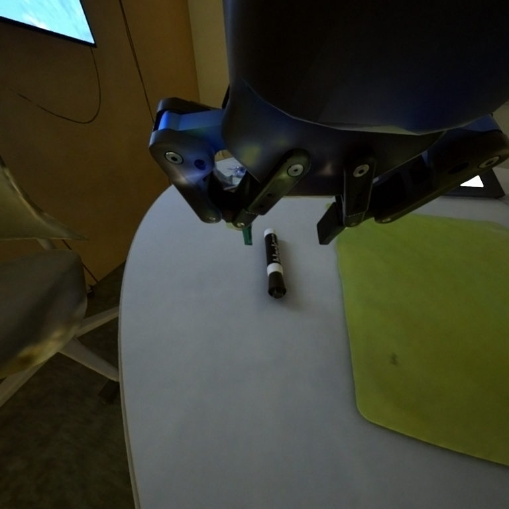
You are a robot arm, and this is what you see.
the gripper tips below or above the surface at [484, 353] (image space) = above
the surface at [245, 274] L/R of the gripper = left
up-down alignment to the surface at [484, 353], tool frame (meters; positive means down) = 0.10
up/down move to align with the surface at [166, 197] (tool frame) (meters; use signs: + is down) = -0.18
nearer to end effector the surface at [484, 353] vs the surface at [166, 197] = surface at [484, 353]
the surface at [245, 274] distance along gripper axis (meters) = 0.06
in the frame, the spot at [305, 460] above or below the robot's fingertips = below
